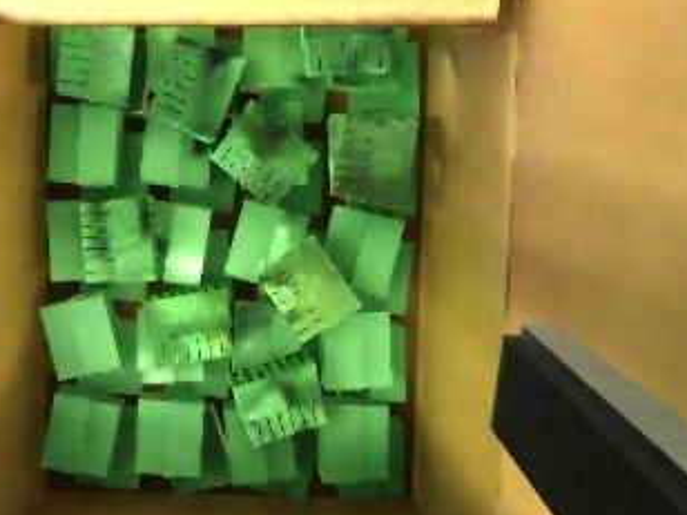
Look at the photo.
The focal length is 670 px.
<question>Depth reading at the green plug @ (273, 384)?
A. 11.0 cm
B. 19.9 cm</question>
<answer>B</answer>
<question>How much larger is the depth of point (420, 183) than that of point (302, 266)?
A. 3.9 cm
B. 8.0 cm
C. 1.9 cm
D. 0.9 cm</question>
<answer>A</answer>
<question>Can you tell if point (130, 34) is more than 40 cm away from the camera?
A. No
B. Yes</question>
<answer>A</answer>
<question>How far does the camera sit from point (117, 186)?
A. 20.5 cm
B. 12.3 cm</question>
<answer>A</answer>
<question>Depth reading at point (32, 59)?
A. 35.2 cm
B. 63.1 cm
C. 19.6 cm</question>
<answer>C</answer>
